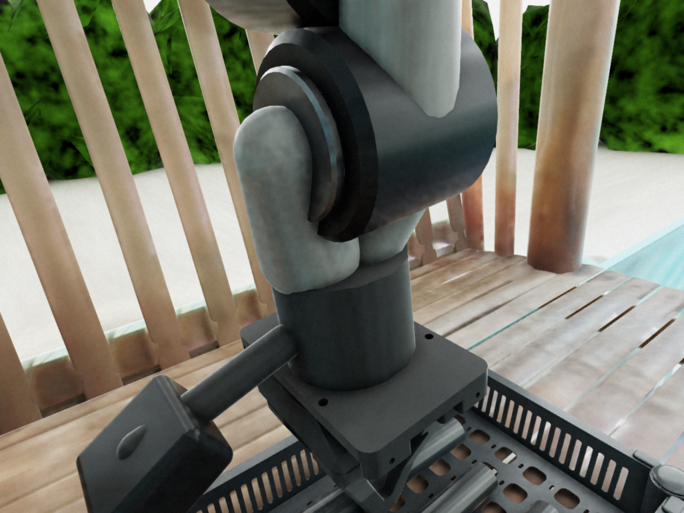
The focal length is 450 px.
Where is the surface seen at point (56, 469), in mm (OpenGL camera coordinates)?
(-195, -146, -311)

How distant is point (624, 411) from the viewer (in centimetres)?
33.3

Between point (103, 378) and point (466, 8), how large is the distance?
0.560 meters

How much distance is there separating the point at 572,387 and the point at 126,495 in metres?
0.333

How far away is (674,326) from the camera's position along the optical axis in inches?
16.93

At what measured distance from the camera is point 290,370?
191 mm

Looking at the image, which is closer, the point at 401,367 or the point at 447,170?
the point at 447,170

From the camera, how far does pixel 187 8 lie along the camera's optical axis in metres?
0.416

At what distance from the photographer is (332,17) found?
4.39 inches

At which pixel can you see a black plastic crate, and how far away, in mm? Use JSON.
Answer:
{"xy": [663, 491], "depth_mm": 226}

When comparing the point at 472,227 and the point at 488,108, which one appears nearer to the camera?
the point at 488,108

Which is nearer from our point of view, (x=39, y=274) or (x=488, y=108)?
(x=488, y=108)

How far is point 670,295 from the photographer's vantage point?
0.482 meters

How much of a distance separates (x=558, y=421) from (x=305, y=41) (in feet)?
0.886

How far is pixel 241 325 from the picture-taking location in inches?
17.93

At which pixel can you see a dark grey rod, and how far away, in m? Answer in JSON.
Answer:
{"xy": [483, 477], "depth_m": 0.260}

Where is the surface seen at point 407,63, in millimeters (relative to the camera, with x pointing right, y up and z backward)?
(15, 44, -104)

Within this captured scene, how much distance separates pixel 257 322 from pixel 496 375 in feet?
0.598

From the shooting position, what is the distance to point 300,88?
107 millimetres
